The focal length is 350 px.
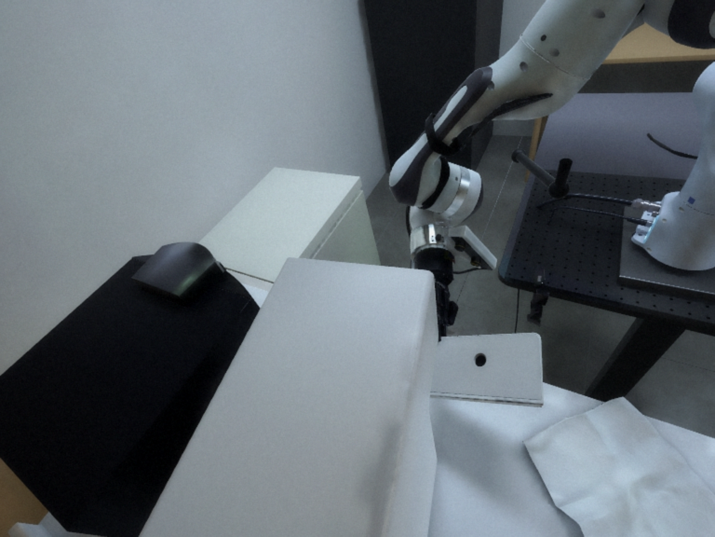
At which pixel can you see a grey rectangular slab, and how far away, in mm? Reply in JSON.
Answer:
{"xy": [482, 362], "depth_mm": 536}

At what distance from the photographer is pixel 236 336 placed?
468 mm

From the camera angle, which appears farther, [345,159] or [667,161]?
[345,159]

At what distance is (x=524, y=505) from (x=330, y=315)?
1.478 ft

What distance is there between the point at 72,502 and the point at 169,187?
1083 millimetres

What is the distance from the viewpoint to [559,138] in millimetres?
1253

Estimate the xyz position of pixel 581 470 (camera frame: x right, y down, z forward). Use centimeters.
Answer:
(34.0, 30.6, 52.4)

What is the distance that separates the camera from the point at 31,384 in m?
0.46

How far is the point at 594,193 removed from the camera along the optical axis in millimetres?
1019

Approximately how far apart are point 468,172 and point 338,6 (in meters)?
1.68

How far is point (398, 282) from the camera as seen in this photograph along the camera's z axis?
350mm

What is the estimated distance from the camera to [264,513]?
9.47 inches

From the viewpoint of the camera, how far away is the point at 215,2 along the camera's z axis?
1215mm

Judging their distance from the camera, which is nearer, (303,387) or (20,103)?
(303,387)

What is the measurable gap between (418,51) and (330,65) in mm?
505

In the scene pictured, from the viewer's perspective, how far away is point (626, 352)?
0.97 m

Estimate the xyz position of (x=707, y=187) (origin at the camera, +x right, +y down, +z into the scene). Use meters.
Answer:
(0.655, -0.151, 0.647)

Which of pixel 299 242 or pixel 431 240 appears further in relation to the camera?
pixel 299 242
